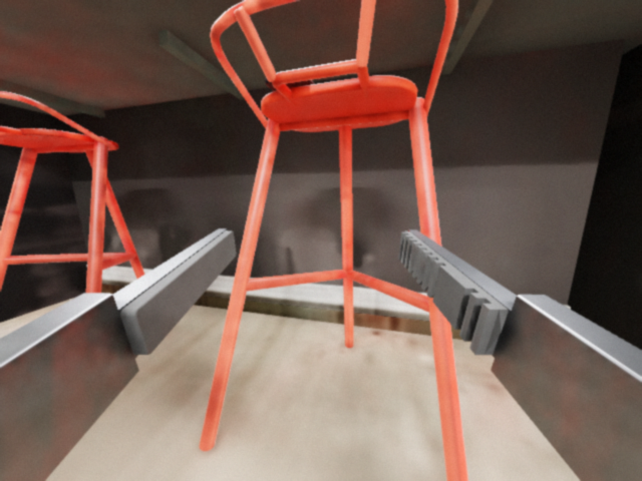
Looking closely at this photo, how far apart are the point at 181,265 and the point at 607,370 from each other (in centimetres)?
8.5

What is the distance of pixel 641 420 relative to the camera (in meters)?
0.03

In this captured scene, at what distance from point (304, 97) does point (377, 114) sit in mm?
175

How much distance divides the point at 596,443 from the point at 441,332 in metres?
0.44

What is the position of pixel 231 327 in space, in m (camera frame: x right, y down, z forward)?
(-0.207, 0.200, 0.524)

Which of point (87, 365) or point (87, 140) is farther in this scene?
point (87, 140)

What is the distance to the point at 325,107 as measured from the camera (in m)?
0.46

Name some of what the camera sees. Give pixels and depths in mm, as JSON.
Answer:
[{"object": "red stool", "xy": [300, 110], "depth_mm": 477}]

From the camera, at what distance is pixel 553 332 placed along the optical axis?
0.04 meters

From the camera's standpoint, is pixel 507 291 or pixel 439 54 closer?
pixel 507 291

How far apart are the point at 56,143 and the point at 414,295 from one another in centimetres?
117.9

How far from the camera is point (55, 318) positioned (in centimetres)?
3.6

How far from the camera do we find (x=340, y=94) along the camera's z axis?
0.40 metres

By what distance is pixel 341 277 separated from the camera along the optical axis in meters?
0.72

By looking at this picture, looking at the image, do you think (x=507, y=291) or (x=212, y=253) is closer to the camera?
(x=507, y=291)

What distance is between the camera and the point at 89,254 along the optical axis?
68.6 centimetres

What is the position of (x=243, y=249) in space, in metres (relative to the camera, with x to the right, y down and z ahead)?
(-0.183, 0.020, 0.534)

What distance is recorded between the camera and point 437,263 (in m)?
0.07
